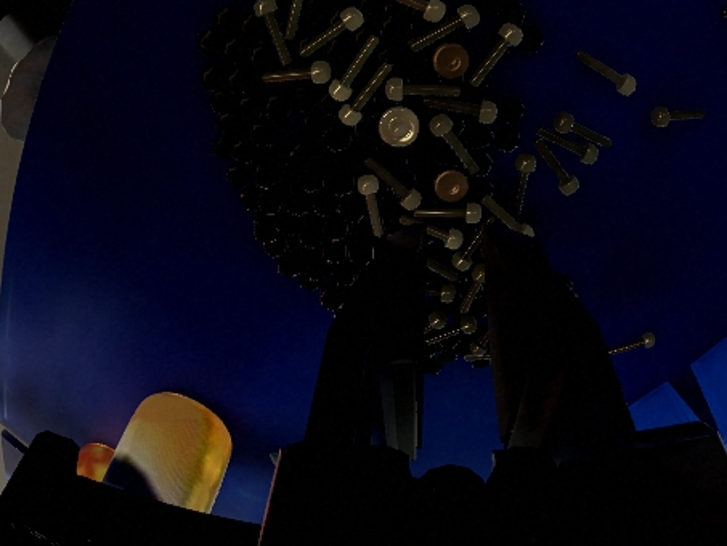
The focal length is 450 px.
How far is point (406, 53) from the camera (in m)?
0.116
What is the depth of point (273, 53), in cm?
11.4
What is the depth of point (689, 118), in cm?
11.6
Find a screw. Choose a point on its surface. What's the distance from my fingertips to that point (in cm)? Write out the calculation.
Where the fingertips would meet: pixel (449, 236), depth ~ 10.9 cm
Screw: pixel (483, 116), depth ~ 11.6 cm
Forward = object depth - fingertip depth = 11.6 - 10.9 = 0.7 cm
Right of the fingertips ~ 1.0 cm
Down from the fingertips ~ -3.2 cm
Straight-line distance = sqrt(forward**2 + right**2 + down**2) = sqrt(0.7**2 + 1.0**2 + (-3.2)**2) = 3.4 cm
